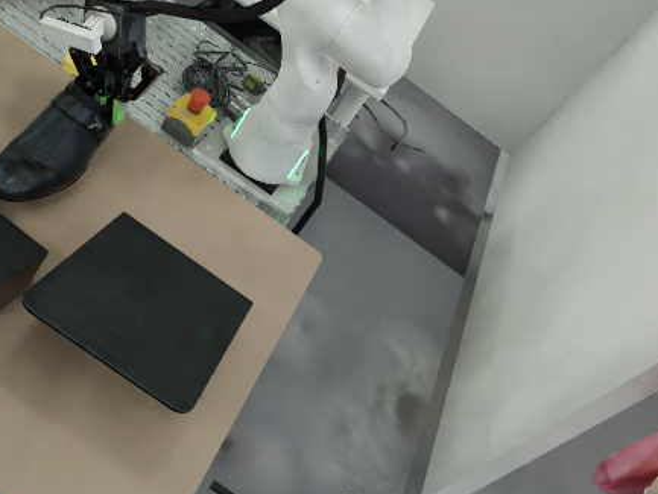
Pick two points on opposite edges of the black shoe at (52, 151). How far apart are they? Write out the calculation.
True size ~ 18.2 cm
Opposite edges: (6, 200), (99, 103)
Size in pixels = sqrt((99 - 6)**2 + (200 - 103)**2) = 134 px
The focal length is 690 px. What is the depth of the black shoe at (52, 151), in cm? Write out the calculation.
Depth = focal length * true size / size in pixels = 690 * 18.2 / 134 = 93.7 cm
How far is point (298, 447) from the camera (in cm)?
198.4
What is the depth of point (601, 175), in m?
2.451
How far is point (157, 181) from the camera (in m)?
1.082
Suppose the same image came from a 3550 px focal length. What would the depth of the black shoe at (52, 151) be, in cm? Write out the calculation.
Depth = focal length * true size / size in pixels = 3550 * 18.2 / 134 = 482.2 cm
